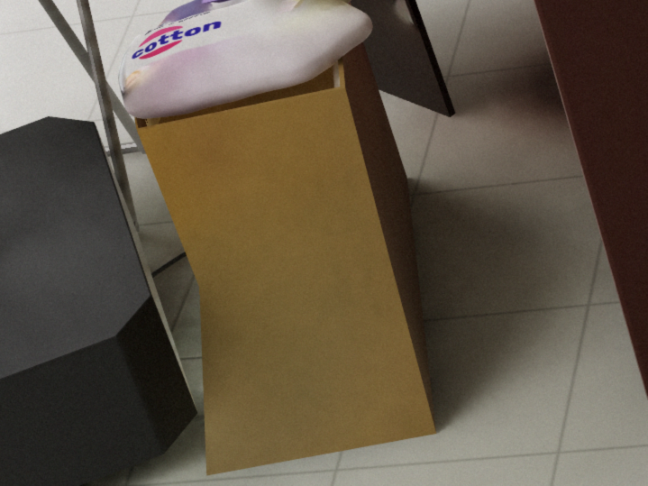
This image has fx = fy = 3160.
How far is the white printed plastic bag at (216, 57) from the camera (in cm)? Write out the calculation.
Physical span: about 35.3 cm
Edge pixels: (119, 83), (369, 17)
Apparent span = sqrt((369 - 119)^2 + (83 - 17)^2) = 259 px
Depth = focal length * physical span / apparent span = 3160 * 35.3 / 259 = 430.7 cm
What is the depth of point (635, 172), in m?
3.813
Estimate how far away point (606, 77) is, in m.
3.736
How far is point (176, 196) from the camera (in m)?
4.258
